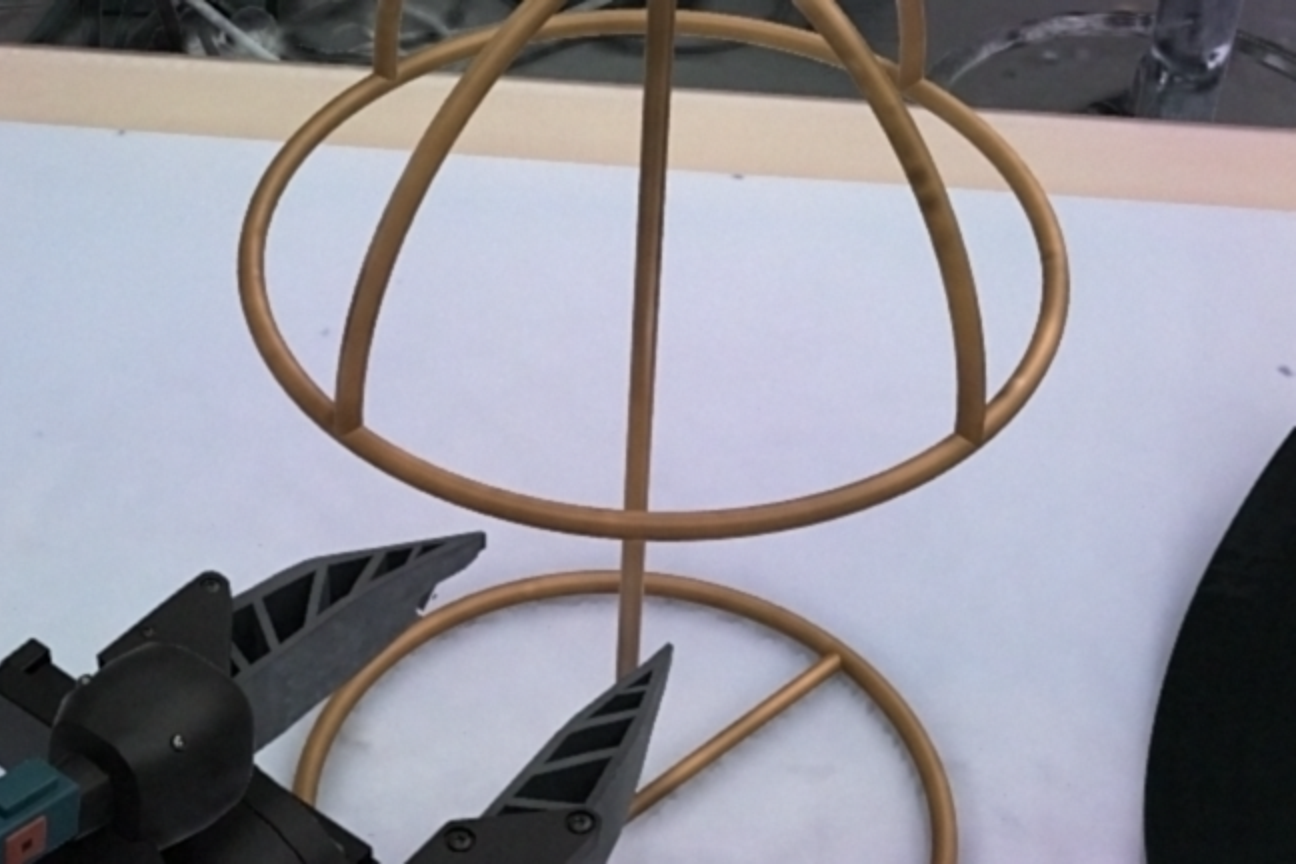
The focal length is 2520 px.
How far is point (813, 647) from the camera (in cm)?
65.9
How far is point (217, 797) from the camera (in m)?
0.428
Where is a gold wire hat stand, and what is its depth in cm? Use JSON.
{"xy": [969, 437], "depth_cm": 45.7}
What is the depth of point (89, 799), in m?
0.415
